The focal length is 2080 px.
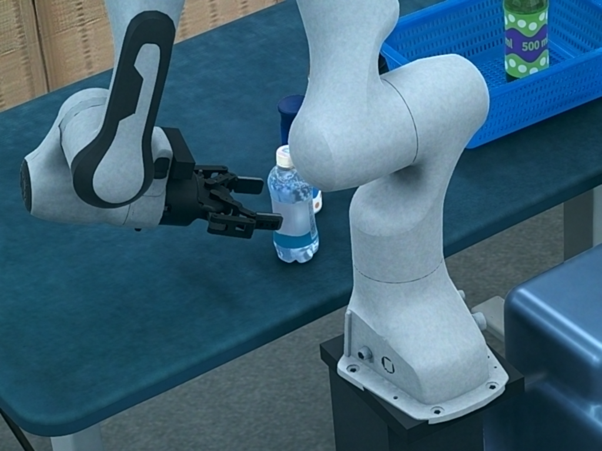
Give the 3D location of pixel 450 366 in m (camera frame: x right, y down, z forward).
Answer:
(0.178, 0.168, 2.486)

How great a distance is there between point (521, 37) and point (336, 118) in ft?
2.549

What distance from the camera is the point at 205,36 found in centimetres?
333.2

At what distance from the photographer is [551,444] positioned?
267.0cm

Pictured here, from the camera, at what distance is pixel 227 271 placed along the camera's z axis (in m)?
2.801

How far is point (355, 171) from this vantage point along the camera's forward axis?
235.7 cm

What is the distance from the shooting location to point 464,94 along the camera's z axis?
7.894 feet

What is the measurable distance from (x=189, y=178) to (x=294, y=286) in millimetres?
223

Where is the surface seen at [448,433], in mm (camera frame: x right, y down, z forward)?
(186, 262, 2626)

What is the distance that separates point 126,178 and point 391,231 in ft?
1.091

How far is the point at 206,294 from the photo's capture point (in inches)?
108.73

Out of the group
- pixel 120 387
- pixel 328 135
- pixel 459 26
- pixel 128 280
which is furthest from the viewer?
pixel 459 26

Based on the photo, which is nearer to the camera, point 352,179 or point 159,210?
point 352,179

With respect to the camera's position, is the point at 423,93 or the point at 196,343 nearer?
the point at 423,93

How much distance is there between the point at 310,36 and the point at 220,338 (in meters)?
0.481

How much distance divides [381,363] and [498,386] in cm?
14.4

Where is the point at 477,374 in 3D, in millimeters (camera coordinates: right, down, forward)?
(212, 180, 2511)

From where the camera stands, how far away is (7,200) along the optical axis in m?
2.984

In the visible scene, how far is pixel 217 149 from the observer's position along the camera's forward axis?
3054mm

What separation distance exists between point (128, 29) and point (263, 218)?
36.6cm

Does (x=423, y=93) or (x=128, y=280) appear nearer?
(x=423, y=93)

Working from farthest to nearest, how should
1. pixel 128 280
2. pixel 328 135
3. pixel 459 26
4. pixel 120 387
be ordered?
pixel 459 26, pixel 128 280, pixel 120 387, pixel 328 135

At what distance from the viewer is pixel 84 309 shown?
108.49 inches
